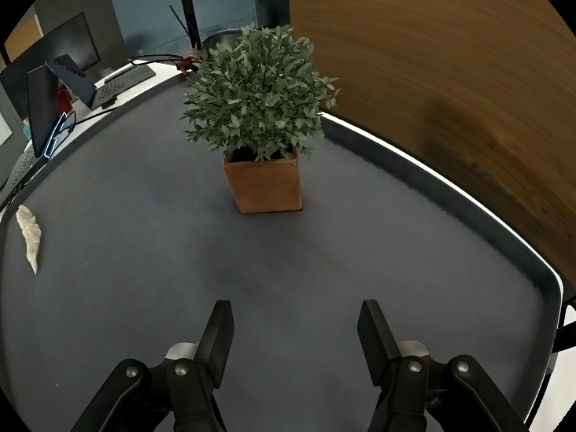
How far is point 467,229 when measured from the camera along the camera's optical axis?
7.53 inches

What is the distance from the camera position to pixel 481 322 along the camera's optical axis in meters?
0.14

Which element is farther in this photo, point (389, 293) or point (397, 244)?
point (397, 244)

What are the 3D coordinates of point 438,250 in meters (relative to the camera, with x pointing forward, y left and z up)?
(0.182, -0.139, -0.032)

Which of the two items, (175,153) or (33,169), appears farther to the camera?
(33,169)

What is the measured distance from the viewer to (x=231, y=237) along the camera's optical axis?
0.21 m

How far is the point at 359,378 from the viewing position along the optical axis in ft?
0.43

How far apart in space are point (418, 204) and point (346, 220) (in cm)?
8.2

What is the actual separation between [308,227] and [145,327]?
0.17m

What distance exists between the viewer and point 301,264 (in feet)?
0.61

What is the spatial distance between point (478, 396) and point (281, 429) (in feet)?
0.43

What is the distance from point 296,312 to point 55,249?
340 millimetres

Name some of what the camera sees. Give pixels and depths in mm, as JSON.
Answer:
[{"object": "potted plant", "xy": [260, 169], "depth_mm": 159}]

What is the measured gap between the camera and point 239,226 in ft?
0.70

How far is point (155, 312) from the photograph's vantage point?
165 millimetres

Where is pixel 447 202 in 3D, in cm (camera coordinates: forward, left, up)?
(20.3, -16.7, 1.5)

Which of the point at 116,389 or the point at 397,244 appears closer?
the point at 116,389

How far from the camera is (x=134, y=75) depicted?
2.092ft
